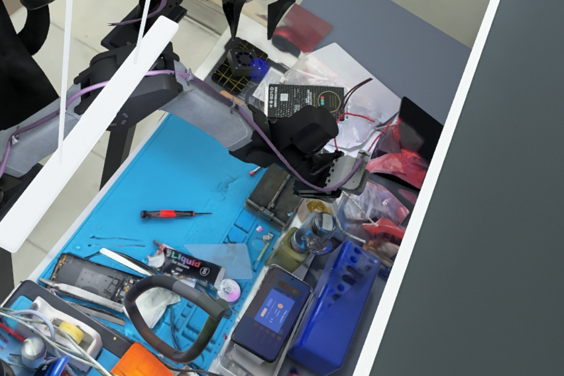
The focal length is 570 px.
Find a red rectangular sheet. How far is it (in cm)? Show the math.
Location: (286, 36)
Opposite edges: (282, 19), (316, 45)
Apparent span = √((316 − 282)² + (45 − 19)²) = 43 px
Actual span ≈ 11.0 cm
Depth = focal length × actual span / apparent span = 570 × 11.0 / 43 = 145.8 cm
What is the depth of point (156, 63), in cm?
75.5
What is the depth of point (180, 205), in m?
1.109
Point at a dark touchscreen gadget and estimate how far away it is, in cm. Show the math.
Location: (268, 319)
Opposite edges: (251, 301), (293, 326)
Apparent span = √((293 − 251)² + (326 − 301)²) = 49 px
Actual span ≈ 8.4 cm
Depth = focal length × actual span / apparent span = 570 × 8.4 / 49 = 97.7 cm
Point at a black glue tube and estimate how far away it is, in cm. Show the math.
Location: (189, 266)
Opposite edges: (164, 261), (222, 279)
Apparent span = √((222 − 164)² + (279 − 261)²) = 61 px
Actual span ≈ 11.1 cm
Depth = focal length × actual span / apparent span = 570 × 11.1 / 61 = 103.7 cm
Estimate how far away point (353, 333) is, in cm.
100.3
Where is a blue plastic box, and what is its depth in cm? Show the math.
Location: (348, 264)
Opposite edges: (310, 369), (362, 248)
Apparent span = √((362 − 310)² + (369 − 248)²) = 132 px
Actual span ≈ 25.0 cm
Depth = focal length × actual span / apparent span = 570 × 25.0 / 132 = 108.0 cm
